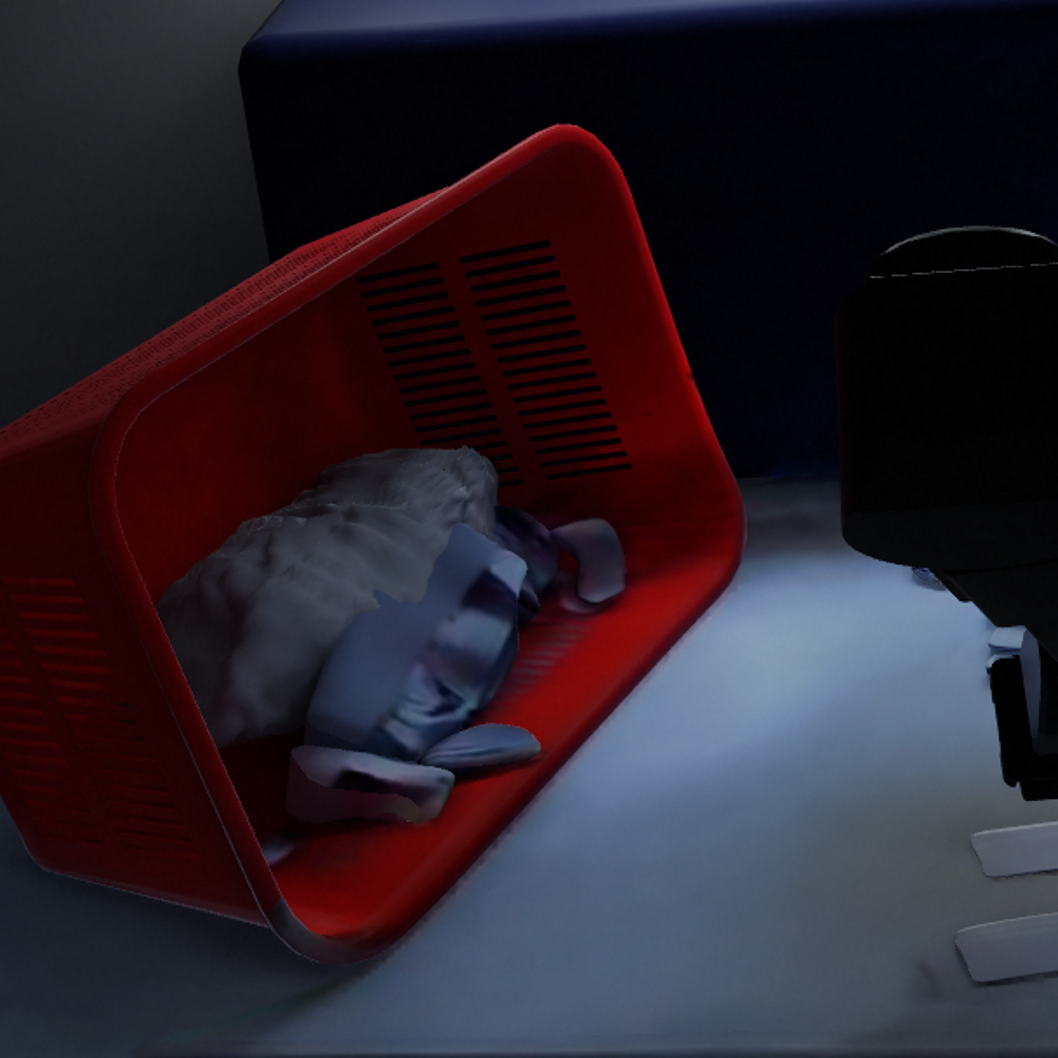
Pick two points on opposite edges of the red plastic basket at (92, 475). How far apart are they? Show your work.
True size ≈ 36.7 cm
Opposite edges: (201, 307), (512, 819)
Size in the image = √((512 - 201)² + (819 - 307)²) = 599 px
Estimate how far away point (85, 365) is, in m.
2.489
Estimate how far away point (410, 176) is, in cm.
195.3
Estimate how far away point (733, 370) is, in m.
1.996
